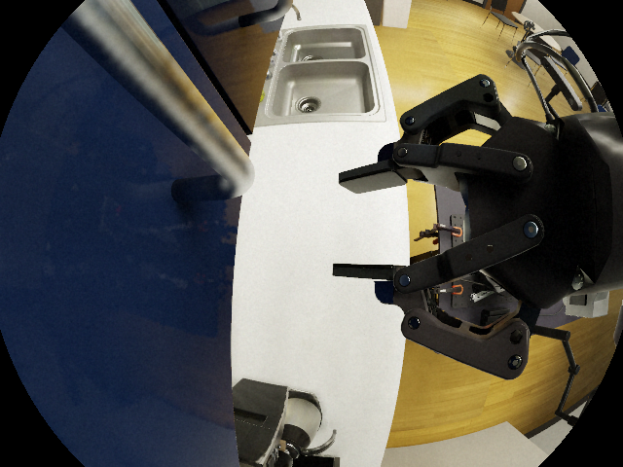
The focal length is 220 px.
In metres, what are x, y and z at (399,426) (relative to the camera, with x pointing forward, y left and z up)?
(1.188, -0.683, -1.499)

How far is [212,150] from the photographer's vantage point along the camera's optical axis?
3.6 cm

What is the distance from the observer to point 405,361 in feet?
4.292

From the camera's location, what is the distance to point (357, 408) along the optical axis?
0.557m

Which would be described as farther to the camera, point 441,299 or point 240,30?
point 441,299

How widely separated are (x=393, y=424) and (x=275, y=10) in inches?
80.75

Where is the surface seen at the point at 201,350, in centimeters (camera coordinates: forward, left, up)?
(7.3, 4.3, -4.7)

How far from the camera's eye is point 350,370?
1.933 ft

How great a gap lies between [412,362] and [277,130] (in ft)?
5.361

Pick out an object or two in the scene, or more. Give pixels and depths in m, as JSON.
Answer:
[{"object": "coffee carafe", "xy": [298, 416], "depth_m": 0.481}]

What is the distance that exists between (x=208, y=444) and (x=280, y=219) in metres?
0.666

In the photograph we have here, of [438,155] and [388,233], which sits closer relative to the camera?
[438,155]

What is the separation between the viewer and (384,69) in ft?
2.585

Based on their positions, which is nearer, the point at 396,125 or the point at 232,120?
the point at 232,120

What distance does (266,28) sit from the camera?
4.46 inches

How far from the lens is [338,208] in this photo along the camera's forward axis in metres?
0.691

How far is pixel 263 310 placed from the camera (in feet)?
2.169

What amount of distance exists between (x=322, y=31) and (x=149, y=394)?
1.520 metres
